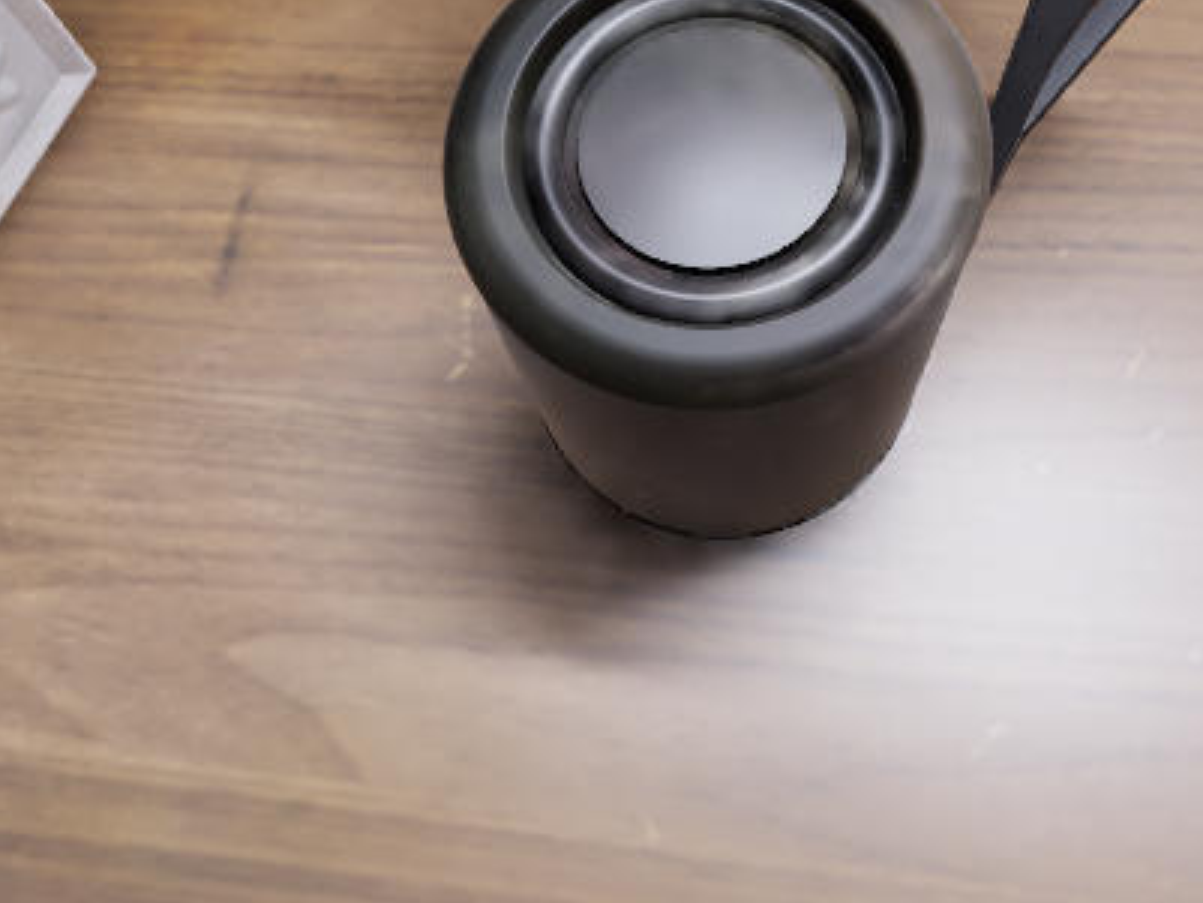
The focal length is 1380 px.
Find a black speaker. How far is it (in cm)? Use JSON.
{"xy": [703, 205], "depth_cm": 19.8}
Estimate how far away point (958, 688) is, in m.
0.268
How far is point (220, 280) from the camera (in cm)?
31.6
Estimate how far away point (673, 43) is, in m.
0.207
